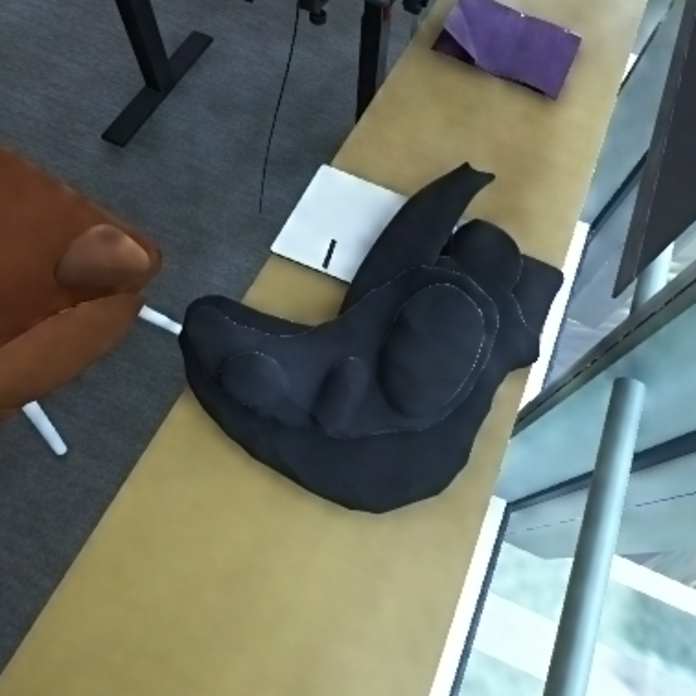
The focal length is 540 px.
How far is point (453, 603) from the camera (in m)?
0.698
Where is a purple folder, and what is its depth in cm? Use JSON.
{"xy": [522, 50], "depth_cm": 118.7}
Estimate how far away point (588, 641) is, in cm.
53.8
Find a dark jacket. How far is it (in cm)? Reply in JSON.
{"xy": [372, 417], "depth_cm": 67.8}
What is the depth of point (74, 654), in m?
0.617
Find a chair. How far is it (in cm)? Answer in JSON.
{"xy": [54, 284], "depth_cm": 110.3}
